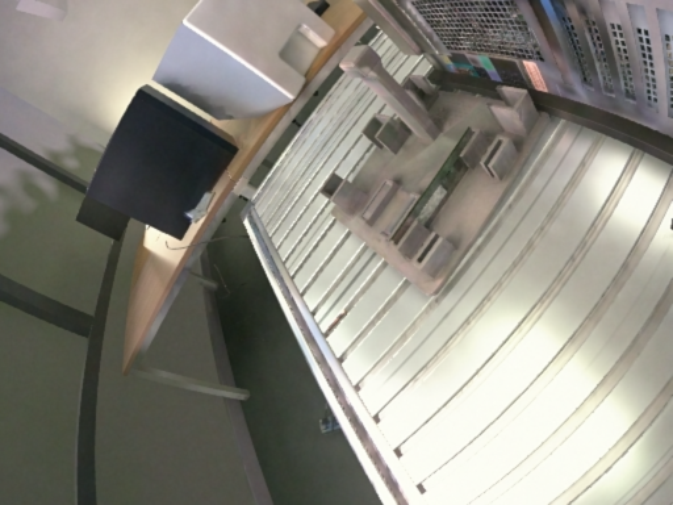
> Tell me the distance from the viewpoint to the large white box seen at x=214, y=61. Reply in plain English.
Its depth is about 85.0 centimeters.
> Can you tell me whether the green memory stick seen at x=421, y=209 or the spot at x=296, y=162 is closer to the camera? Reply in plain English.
It's the green memory stick seen at x=421, y=209.
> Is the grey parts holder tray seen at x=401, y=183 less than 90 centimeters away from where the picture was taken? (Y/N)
Y
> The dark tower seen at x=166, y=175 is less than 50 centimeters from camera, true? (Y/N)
N
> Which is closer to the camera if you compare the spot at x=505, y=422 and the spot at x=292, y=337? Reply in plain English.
The spot at x=505, y=422 is nearer the lens.
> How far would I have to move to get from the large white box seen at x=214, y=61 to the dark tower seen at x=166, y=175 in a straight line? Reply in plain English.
About 44.3 centimeters, straight-line.
